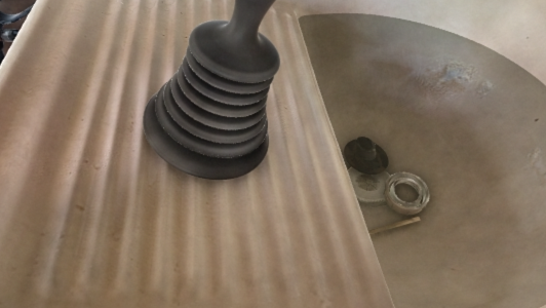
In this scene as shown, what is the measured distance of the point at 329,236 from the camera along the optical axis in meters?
0.33

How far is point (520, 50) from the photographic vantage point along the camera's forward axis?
48.6 cm

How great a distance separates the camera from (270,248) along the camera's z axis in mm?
304

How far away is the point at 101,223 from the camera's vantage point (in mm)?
268

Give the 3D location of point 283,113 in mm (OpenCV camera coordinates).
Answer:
(6, -43, 405)

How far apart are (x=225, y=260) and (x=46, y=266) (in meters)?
0.11

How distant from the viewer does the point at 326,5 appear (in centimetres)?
56.4

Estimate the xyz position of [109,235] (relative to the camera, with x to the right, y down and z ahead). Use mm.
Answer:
(-109, 51, 267)

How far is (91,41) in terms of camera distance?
0.37 m

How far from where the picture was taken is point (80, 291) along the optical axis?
0.24m

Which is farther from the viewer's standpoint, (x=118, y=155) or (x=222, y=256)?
(x=118, y=155)

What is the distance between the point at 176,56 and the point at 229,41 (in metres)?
0.14

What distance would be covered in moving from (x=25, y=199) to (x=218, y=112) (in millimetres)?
139

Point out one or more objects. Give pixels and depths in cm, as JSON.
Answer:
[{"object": "grey plunger", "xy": [198, 114], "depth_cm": 29.5}]

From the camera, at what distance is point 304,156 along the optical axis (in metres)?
0.38

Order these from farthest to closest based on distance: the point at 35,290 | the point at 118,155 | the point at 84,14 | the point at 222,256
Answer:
1. the point at 84,14
2. the point at 118,155
3. the point at 222,256
4. the point at 35,290
